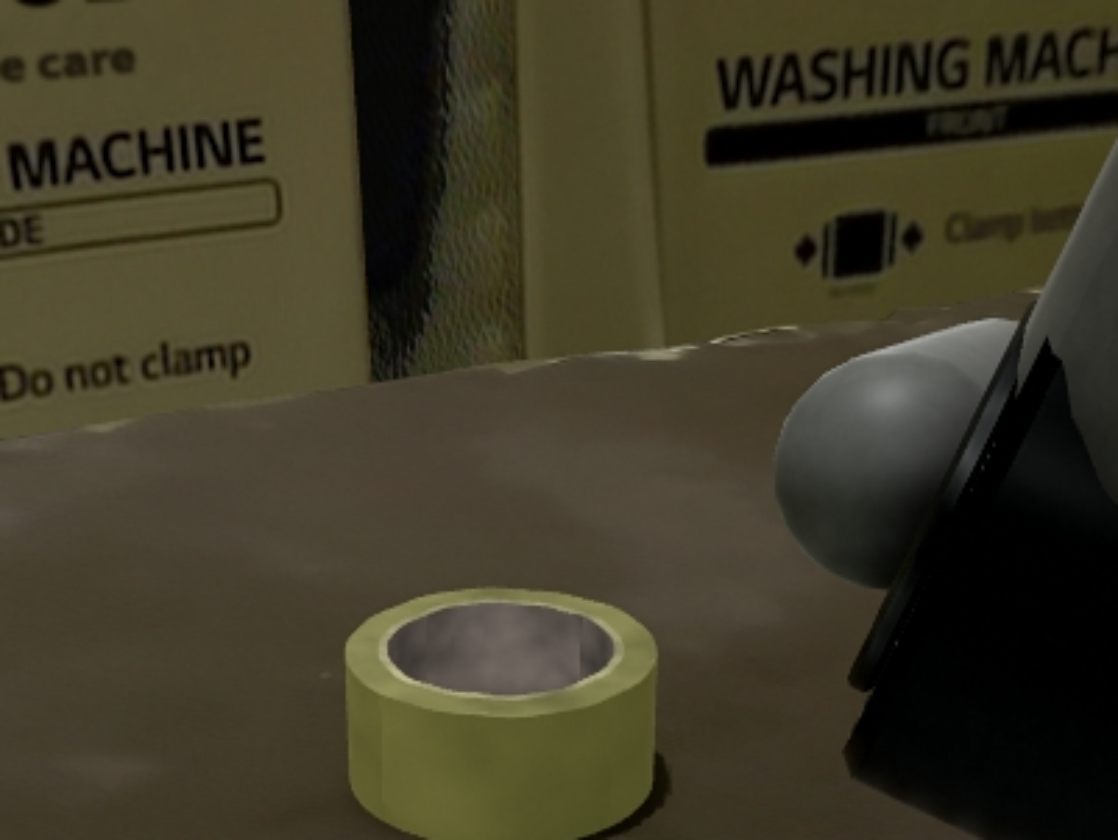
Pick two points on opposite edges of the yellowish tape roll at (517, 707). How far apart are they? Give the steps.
Real size ≈ 9.8 cm
Opposite edges: (348, 718), (654, 718)
Size in the image = 654 − 348 = 306 px
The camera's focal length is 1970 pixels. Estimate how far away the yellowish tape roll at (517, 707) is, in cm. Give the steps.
Distance = focal length × real size ÷ size in the image = 1970 × 9.8 ÷ 306 = 63.1 cm
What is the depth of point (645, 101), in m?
1.49
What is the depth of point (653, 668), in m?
0.63
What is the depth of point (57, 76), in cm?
127.6
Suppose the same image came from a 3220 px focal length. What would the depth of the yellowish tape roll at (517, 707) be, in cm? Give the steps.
Distance = focal length × real size ÷ size in the image = 3220 × 9.8 ÷ 306 = 103.1 cm
